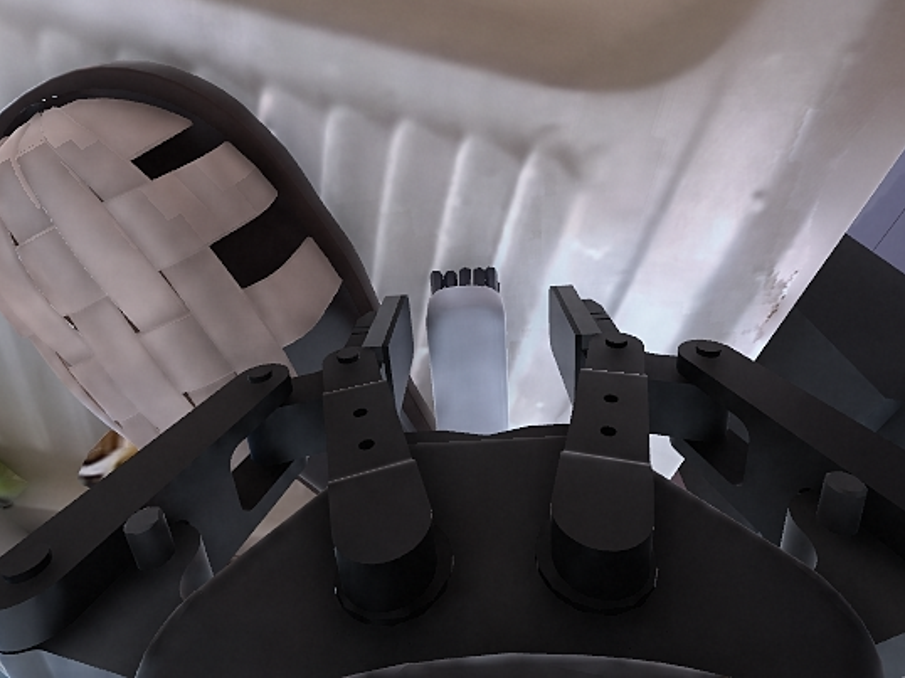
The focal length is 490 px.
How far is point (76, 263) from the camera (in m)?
0.121
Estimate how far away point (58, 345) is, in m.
0.133
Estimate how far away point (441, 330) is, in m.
0.151
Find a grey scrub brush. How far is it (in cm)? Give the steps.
Pixel: (480, 404)
Opposite edges: (429, 352), (506, 349)
Size in pixels = sqrt((506 - 429)^2 + (352 - 349)^2) = 77 px
Actual size ≈ 2.5 cm
Distance from the camera = focal length * actual size / size in pixels = 490 * 2.5 / 77 = 15.9 cm
